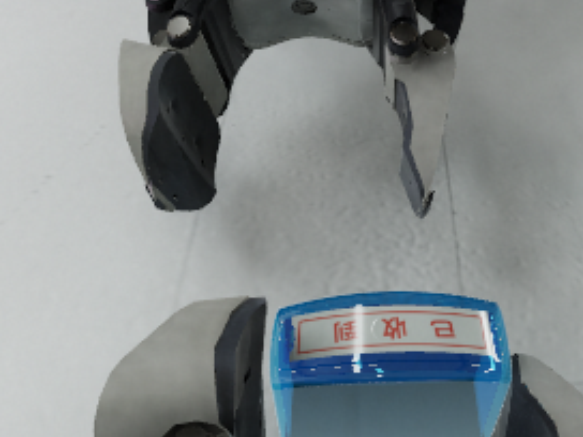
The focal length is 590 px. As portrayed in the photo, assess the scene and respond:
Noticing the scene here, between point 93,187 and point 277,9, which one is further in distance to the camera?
point 93,187

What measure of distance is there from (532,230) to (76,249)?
0.163 meters

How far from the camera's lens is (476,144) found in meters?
0.223

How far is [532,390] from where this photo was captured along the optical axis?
96 mm

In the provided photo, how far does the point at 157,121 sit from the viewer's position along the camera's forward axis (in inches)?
5.80

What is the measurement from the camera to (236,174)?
224mm

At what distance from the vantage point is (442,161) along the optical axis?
21.9cm

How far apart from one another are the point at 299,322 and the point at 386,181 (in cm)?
11.5

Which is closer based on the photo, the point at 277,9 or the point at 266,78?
the point at 277,9

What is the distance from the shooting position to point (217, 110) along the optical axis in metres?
0.196

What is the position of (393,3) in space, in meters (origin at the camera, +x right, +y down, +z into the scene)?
(0.029, -0.062, 0.159)

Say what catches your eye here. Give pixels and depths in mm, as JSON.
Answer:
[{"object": "blue plastic stamp", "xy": [457, 363], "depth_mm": 101}]

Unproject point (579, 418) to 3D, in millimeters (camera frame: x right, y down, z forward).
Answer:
(47, 36, 87)

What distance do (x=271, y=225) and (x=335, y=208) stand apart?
0.024m

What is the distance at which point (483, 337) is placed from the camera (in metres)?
0.104

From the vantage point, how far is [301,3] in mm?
187

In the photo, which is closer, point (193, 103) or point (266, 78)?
point (193, 103)

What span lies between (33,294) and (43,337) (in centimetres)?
1.9
